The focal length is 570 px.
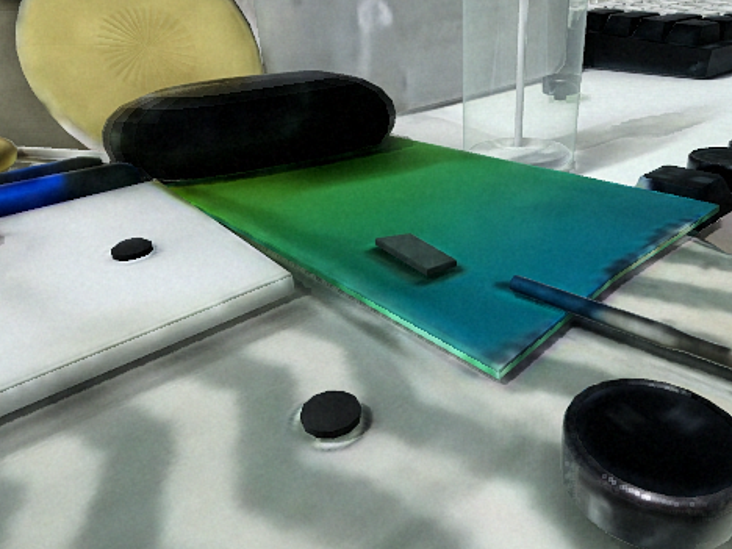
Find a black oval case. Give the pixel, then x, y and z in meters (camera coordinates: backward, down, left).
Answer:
(213,133), at (-0.147, -0.036, 0.039)

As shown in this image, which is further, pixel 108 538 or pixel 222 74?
pixel 222 74

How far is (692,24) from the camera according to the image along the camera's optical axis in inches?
10.71

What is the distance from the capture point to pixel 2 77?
0.668 feet

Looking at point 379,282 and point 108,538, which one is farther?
point 379,282

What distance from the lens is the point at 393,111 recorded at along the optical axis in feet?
0.549

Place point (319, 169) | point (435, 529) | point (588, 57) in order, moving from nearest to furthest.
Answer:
point (435, 529) < point (319, 169) < point (588, 57)

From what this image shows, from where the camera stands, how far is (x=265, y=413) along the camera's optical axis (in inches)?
2.95

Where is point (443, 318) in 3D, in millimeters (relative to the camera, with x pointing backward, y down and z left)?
(-86, 7, -12)

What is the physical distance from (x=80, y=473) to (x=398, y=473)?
0.038 m

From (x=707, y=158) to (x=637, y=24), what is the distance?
204 mm

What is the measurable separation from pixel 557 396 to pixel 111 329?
0.065m

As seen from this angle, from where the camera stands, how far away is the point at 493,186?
13.4 cm

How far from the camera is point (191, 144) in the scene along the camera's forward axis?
147 mm

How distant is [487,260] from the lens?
10.1cm

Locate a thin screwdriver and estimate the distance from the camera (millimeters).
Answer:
[654, 333], 74 millimeters

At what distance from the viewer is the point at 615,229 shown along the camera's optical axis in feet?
0.354

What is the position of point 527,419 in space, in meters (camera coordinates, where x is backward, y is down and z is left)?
(-0.069, 0.018, -0.020)
